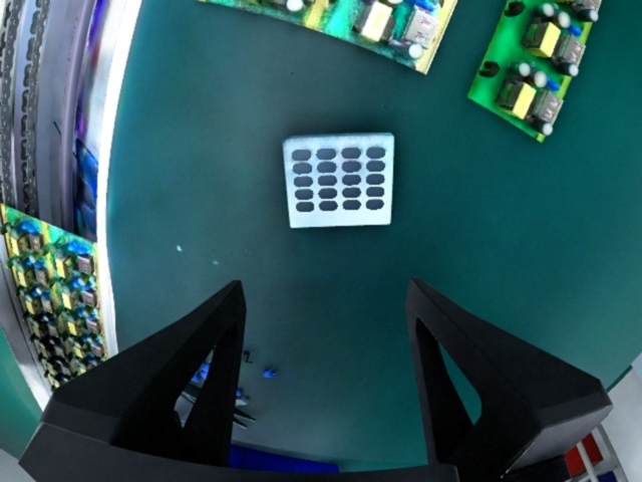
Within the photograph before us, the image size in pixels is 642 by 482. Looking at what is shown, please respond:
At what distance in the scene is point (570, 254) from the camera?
0.534ft

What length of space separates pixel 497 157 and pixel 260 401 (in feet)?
0.734

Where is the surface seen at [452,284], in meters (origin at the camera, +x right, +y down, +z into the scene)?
(0.072, 0.024, 0.172)

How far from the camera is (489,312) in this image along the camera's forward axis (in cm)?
18.4

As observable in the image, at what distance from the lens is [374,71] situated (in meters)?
0.120

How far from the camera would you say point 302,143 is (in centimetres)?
12.8

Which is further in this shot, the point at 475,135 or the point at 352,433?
the point at 352,433

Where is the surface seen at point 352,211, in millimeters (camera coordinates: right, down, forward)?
(14, -13, 143)

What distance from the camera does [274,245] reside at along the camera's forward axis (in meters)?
0.161

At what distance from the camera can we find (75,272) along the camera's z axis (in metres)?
0.180

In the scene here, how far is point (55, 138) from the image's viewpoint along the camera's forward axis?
23.0cm

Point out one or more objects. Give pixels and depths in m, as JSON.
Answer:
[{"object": "green circuit board strip", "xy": [515, 56], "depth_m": 0.111}, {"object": "green circuit board panel", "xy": [46, 297], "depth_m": 0.198}, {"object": "white component tray", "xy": [317, 189], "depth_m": 0.138}]

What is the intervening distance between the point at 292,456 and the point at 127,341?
199mm

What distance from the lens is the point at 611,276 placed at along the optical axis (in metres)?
0.172

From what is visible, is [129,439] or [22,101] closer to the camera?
[129,439]

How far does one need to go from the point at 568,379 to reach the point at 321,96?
0.124 m

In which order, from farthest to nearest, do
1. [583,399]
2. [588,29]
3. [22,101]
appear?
[22,101], [588,29], [583,399]

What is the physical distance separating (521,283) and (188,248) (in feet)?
0.618
